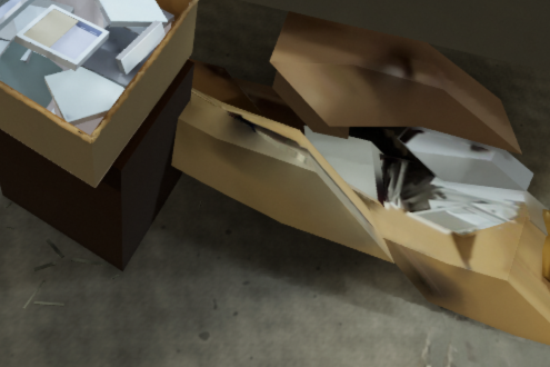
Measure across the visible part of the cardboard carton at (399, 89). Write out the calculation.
True size ≈ 23.4 cm
Edge pixels: (391, 126), (411, 39)
Size in the image = sqrt((411 - 391)^2 + (126 - 39)^2) = 89 px
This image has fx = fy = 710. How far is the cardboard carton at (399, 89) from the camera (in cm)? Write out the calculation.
Depth = focal length * true size / size in the image = 710 * 23.4 / 89 = 186.7 cm
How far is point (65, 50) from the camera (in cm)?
129.9
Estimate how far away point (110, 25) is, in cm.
135.5
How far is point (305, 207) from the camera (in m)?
1.695
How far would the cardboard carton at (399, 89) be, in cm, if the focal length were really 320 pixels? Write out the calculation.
Depth = focal length * true size / size in the image = 320 * 23.4 / 89 = 84.1 cm
